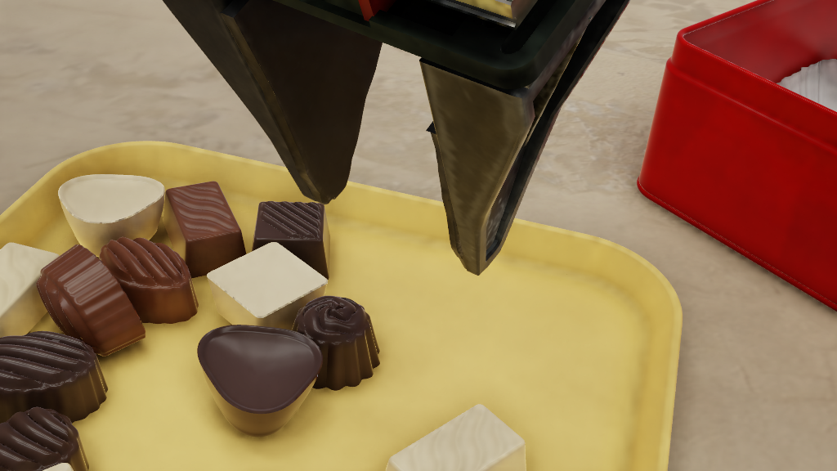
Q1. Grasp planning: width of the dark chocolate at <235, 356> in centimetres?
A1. Just about 2.9 centimeters.

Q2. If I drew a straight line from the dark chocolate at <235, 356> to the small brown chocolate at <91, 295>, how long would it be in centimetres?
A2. That's roughly 4.7 centimeters.

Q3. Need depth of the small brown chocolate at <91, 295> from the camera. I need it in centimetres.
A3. I'd say 29.0 centimeters.

